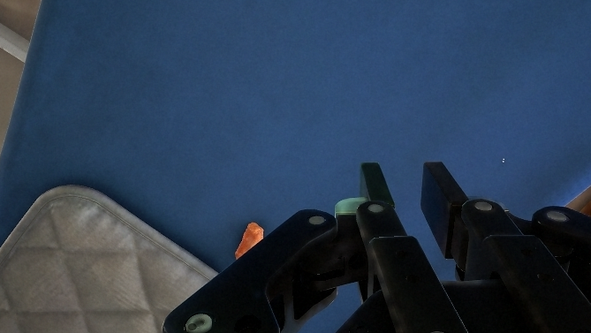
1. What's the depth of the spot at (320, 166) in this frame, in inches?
10.8 in.
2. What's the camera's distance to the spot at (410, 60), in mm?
246 mm.
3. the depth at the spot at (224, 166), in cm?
27.6 cm.
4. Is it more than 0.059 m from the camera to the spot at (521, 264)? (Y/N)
Y.
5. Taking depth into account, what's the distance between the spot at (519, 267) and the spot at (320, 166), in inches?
7.3 in.
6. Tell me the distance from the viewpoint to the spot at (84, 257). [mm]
292 mm.
